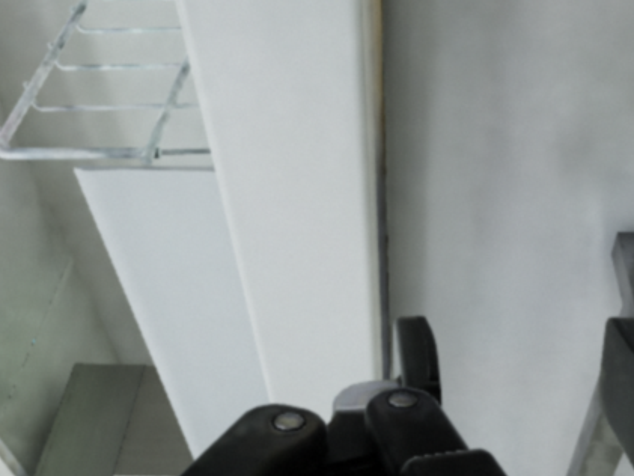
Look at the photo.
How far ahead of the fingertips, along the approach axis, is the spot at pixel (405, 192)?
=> roughly 0.057 meters
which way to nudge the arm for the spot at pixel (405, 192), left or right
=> left
